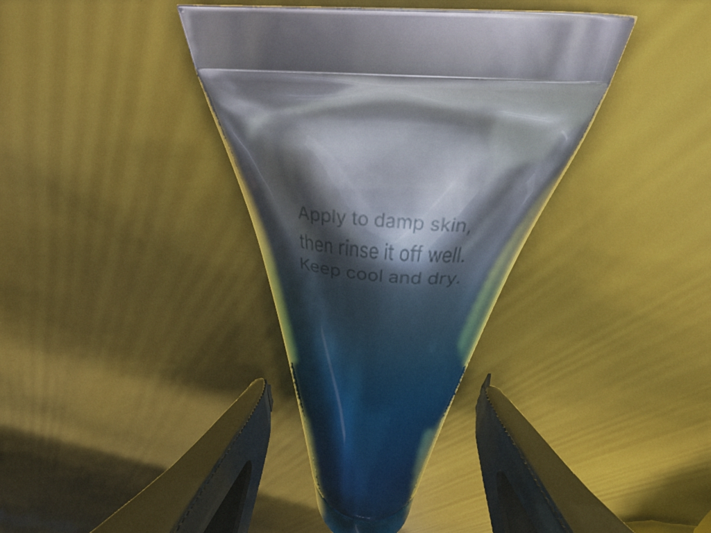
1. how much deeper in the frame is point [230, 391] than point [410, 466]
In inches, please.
1.6 inches
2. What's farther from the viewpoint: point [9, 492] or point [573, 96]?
Point [9, 492]
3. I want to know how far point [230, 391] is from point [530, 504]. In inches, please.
3.7 inches
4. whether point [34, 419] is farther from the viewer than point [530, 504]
Yes
